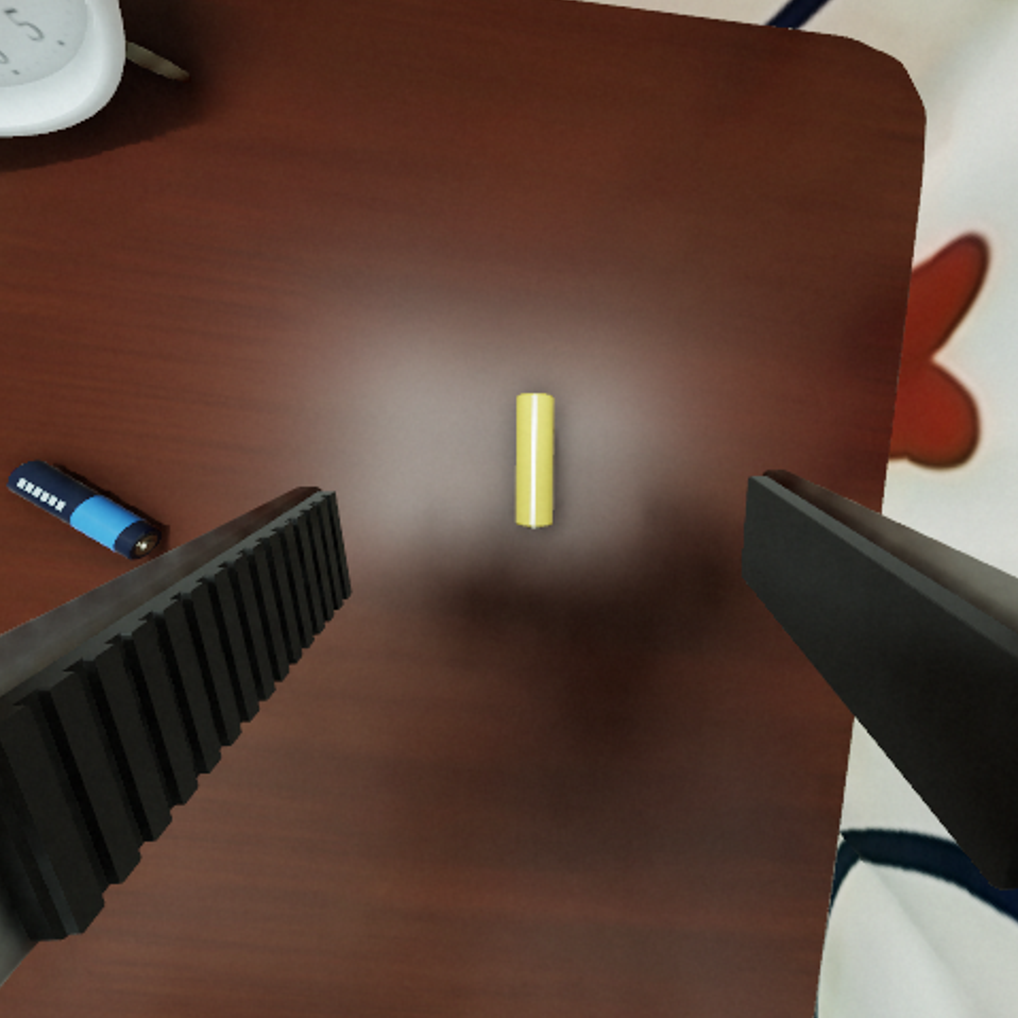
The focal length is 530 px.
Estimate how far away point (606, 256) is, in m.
0.21
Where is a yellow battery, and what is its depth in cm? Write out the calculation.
Position in the image: (528, 487)
Edge pixels: (535, 393), (535, 529)
Apparent span = 529 - 393 = 136 px
Actual span ~ 4.9 cm
Distance from the camera = focal length * actual span / apparent span = 530 * 4.9 / 136 = 19.1 cm
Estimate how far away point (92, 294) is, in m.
0.20
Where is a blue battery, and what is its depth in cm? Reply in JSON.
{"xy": [69, 500], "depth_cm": 18.9}
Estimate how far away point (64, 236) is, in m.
0.20
